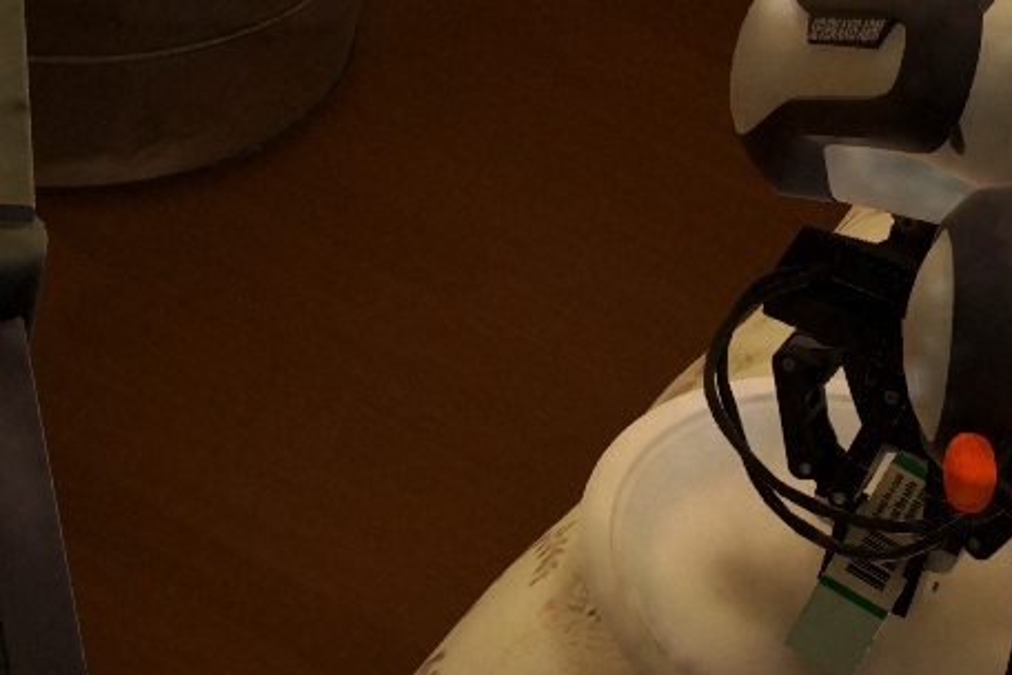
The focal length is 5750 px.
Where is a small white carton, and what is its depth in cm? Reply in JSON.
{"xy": [855, 585], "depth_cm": 239.4}
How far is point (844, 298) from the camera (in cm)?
226.6
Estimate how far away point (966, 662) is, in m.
2.463
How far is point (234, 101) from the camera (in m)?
3.797
